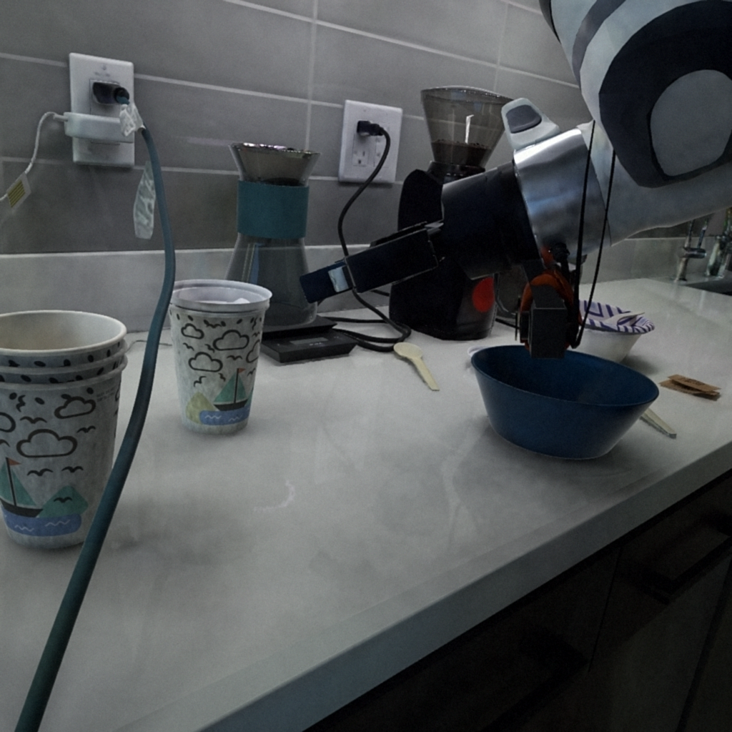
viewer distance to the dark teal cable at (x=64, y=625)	29 cm
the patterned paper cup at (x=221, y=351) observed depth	55 cm
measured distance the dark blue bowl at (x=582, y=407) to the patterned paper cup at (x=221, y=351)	31 cm
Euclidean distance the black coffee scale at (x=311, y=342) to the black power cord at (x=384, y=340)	13 cm
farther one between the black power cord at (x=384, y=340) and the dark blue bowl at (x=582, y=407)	the black power cord
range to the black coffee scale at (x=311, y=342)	82 cm
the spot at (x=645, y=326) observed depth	89 cm
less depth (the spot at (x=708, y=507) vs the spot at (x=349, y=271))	the spot at (x=349, y=271)
